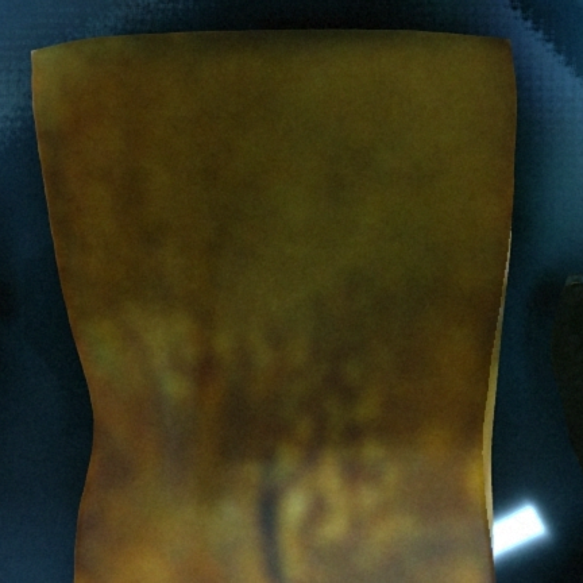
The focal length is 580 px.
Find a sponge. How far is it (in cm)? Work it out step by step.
Position in the image: (212, 243)
Edges: (66, 306), (504, 306)
Span in the image = 504 - 66 = 438 px
Real span ~ 5.4 cm
Depth = focal length * real span / span in the image = 580 * 5.4 / 438 = 7.2 cm
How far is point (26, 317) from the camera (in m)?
0.096
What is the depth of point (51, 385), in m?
0.098
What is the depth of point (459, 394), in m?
0.072
